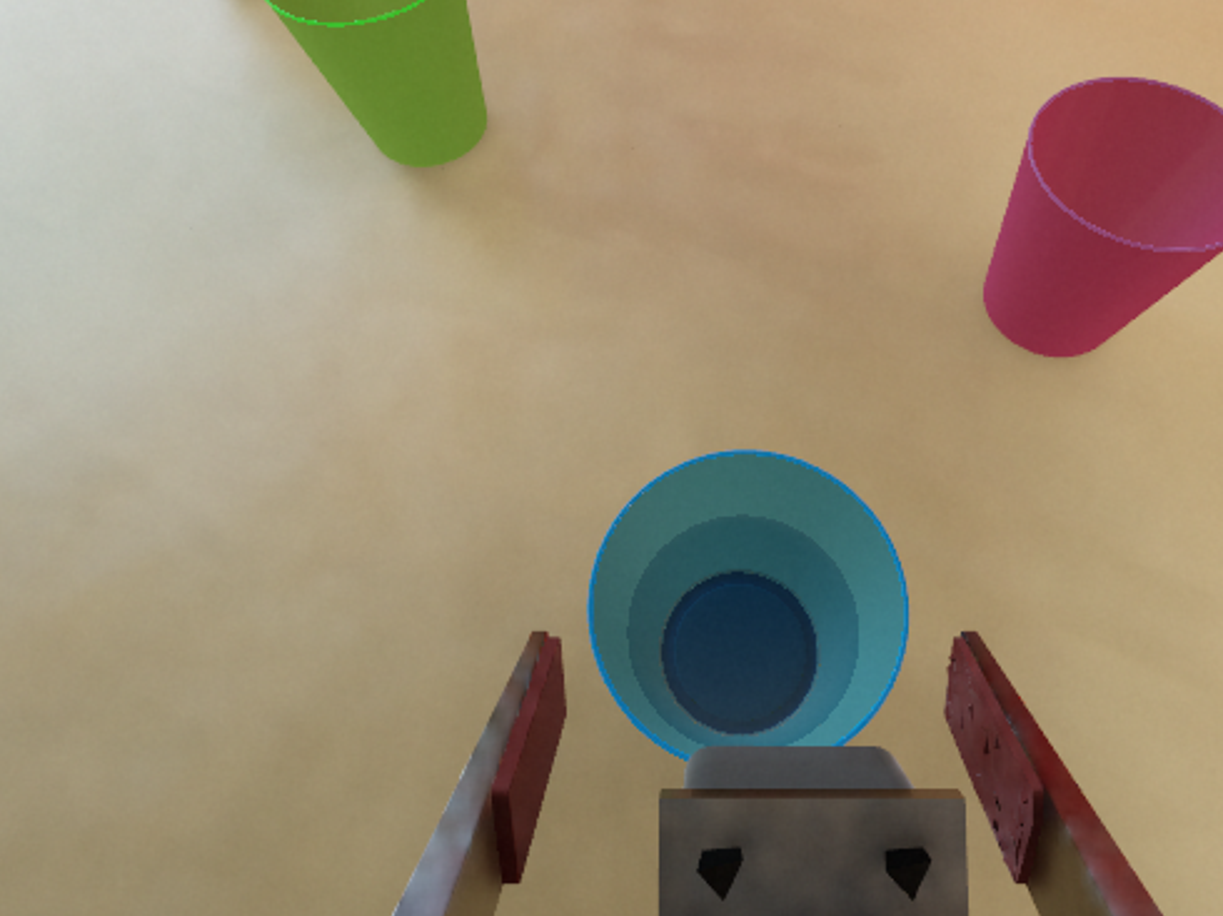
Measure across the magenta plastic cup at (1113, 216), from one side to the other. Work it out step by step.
Real size ≈ 7.6 cm
Opposite edges: (1036, 115), (1170, 291)
Size in pixels = √((1170 − 1036)² + (291 − 115)²) = 221 px
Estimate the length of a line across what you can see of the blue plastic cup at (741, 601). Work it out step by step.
Real size ≈ 7.9 cm
Opposite edges: (586, 617), (905, 586)
Size in pixels = √((905 − 586)² + (617 − 586)²) = 321 px
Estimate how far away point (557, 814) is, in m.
0.224
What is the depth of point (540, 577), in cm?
25.7
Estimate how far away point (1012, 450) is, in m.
0.278
